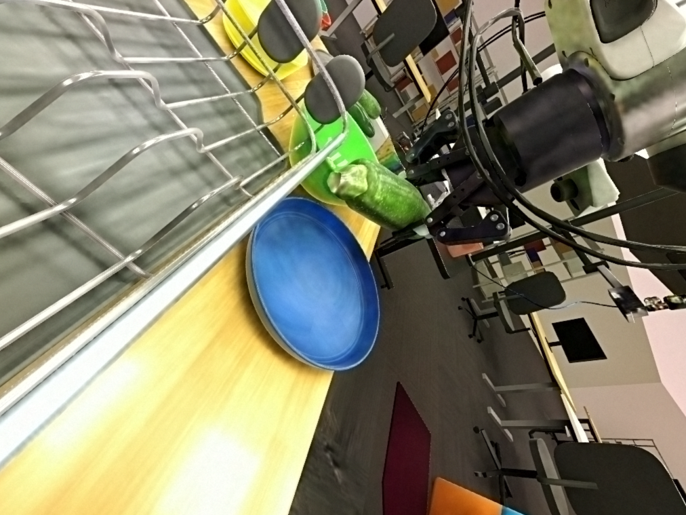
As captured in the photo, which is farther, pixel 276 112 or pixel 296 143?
pixel 276 112

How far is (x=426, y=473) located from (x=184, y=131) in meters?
2.054

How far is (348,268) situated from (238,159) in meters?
0.185

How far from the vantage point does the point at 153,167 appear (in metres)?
0.162

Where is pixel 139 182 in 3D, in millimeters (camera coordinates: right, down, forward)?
(-121, -45, 152)

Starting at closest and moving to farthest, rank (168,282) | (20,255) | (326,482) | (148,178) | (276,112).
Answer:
(168,282) → (20,255) → (148,178) → (276,112) → (326,482)

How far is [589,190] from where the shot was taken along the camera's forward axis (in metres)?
0.237

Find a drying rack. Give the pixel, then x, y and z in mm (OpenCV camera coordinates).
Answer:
[295,16], at (-39, -195, 208)

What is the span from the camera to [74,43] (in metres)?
0.154

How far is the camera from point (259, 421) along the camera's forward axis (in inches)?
7.33

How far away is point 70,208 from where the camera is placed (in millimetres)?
122

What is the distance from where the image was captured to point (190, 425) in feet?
0.506

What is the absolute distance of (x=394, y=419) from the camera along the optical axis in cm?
151.0

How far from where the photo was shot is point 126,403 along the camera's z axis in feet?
0.447

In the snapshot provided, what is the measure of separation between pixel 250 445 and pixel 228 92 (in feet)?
0.898

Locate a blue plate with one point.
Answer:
(326, 284)

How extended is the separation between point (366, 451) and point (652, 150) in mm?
1478

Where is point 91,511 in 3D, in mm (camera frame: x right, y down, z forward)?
(-114, 114, 115)

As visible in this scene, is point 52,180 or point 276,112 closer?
point 52,180
